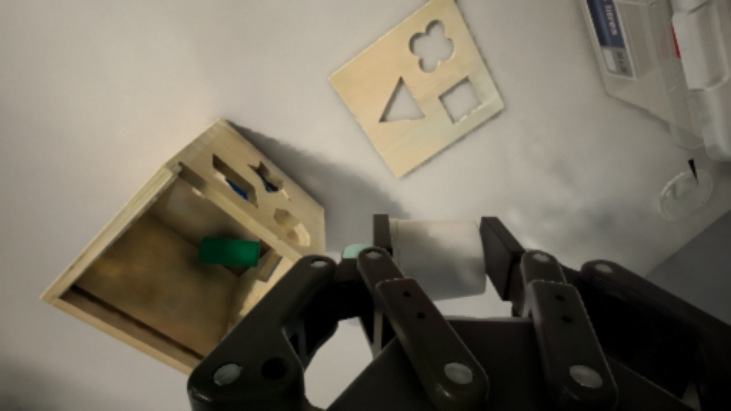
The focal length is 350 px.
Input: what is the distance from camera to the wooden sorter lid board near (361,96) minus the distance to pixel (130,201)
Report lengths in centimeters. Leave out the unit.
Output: 12.3
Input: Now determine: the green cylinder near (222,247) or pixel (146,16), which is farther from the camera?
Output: green cylinder near (222,247)
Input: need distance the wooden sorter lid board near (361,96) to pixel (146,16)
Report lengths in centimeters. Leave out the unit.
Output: 19.6
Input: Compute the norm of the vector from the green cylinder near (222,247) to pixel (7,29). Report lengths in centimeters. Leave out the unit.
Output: 25.2
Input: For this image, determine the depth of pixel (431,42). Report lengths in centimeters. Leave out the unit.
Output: 33.7
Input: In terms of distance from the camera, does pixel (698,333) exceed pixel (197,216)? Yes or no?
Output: No
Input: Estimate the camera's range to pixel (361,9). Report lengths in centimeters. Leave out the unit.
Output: 31.8
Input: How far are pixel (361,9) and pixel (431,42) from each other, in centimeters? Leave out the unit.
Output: 7.2
